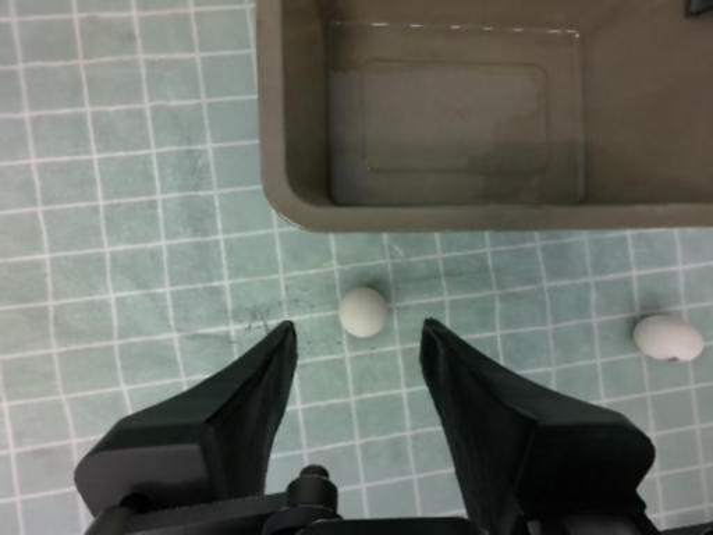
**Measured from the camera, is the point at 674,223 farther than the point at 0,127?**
No.

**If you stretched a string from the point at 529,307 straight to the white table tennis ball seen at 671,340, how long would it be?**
108 millimetres.

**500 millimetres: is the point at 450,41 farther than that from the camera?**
No.

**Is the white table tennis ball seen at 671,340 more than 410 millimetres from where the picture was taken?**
No.

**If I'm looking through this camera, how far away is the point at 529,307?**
246 millimetres.

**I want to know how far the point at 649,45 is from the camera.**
202 millimetres.

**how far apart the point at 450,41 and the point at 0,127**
393 millimetres.

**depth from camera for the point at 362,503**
238 millimetres.

